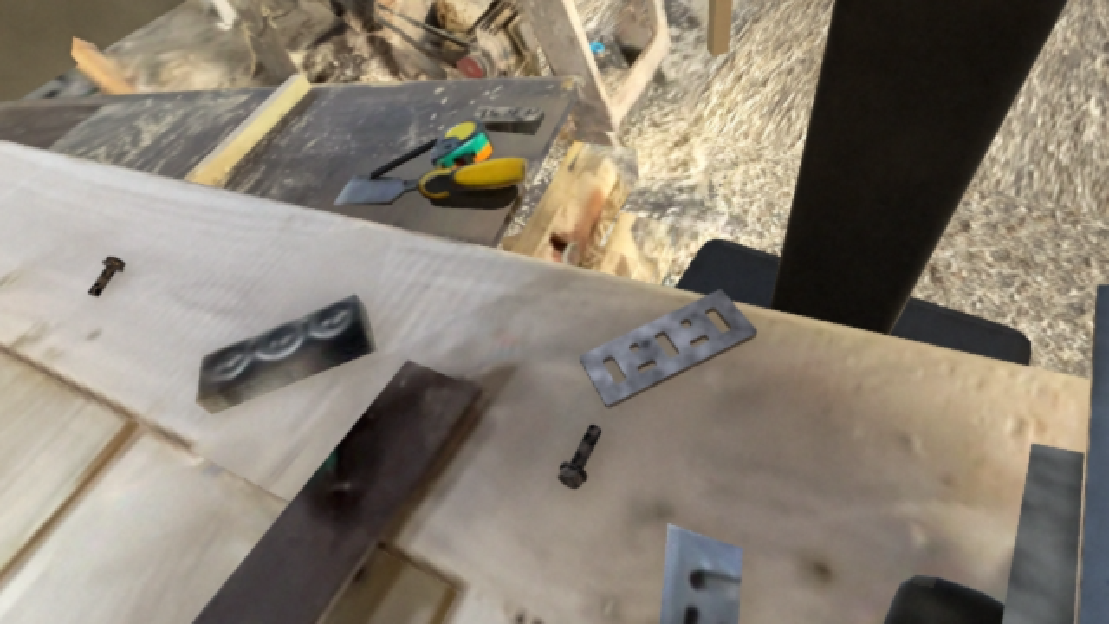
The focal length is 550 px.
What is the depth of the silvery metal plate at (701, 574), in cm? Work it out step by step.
Actual size ≈ 2.3 cm
Opposite edges: (663, 573), (741, 577)
Apparent size = sqrt((741 - 663)^2 + (577 - 573)^2) = 78 px
Distance from the camera = focal length * actual size / apparent size = 550 * 2.3 / 78 = 16.2 cm
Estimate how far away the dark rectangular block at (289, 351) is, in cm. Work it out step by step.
Actual size ≈ 8.0 cm
Opposite edges: (197, 388), (368, 321)
Apparent size = sqrt((368 - 197)^2 + (388 - 321)^2) = 184 px
Distance from the camera = focal length * actual size / apparent size = 550 * 8.0 / 184 = 23.9 cm
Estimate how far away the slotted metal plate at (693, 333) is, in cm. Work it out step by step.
Actual size ≈ 6.8 cm
Opposite edges: (592, 383), (739, 311)
Apparent size = sqrt((739 - 592)^2 + (383 - 311)^2) = 164 px
Distance from the camera = focal length * actual size / apparent size = 550 * 6.8 / 164 = 22.8 cm
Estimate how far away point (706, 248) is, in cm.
110.9
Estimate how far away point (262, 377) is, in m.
0.239
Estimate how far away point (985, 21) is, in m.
0.395
